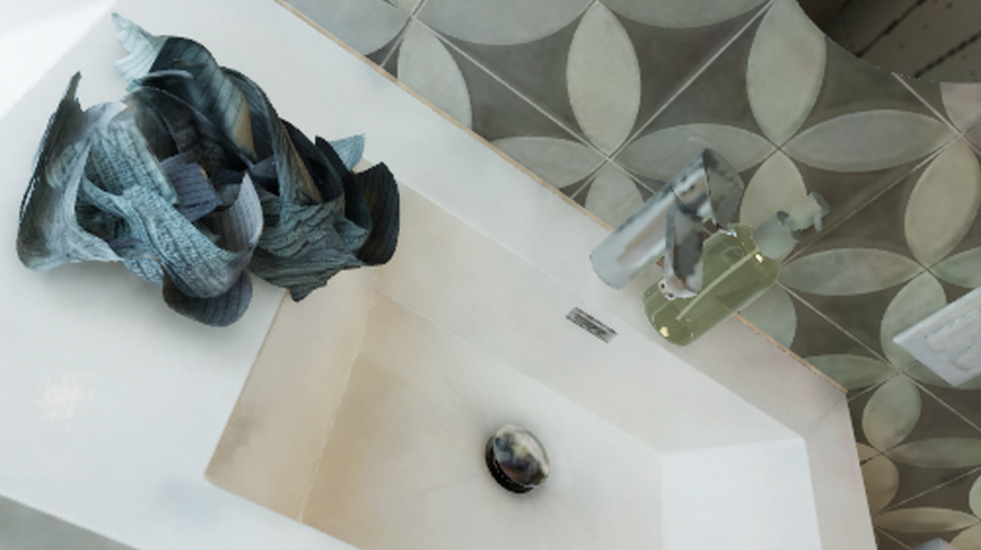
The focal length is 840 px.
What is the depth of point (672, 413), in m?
0.887
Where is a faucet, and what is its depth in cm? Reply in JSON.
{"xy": [611, 255], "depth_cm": 80.2}
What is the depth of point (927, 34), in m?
0.676
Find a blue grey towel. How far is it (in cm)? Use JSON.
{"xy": [275, 202], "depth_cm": 52.5}
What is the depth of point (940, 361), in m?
0.953
